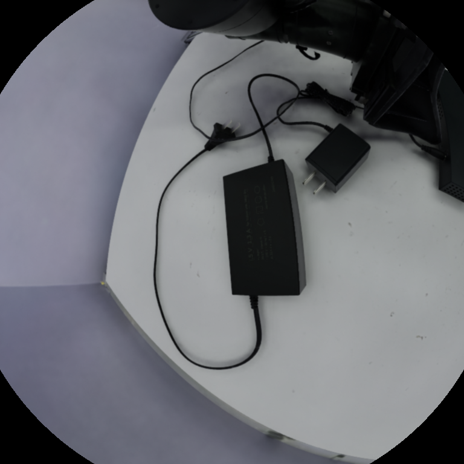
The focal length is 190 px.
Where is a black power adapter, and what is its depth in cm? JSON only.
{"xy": [278, 246], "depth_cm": 13.4}
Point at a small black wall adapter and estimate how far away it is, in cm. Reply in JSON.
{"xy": [331, 161], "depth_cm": 12.5}
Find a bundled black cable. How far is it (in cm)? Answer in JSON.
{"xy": [342, 105], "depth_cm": 12.9}
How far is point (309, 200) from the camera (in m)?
0.158
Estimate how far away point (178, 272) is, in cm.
23.6
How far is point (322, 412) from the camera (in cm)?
12.1
